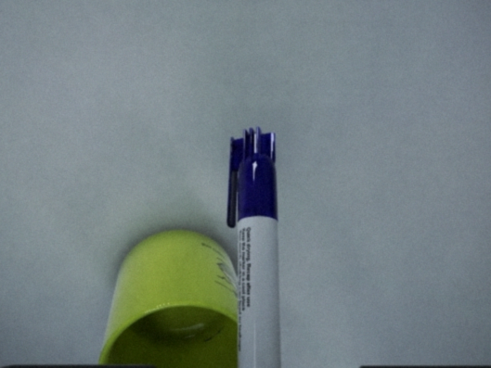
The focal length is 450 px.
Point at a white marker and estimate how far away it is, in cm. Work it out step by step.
Pixel: (258, 259)
Edge pixels: (237, 291), (279, 291)
Span in the image = 279 - 237 = 42 px
Actual span ~ 1.4 cm
Depth = focal length * actual span / span in the image = 450 * 1.4 / 42 = 15.0 cm
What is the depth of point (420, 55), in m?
0.308
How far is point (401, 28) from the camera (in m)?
0.300
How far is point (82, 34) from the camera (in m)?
0.266
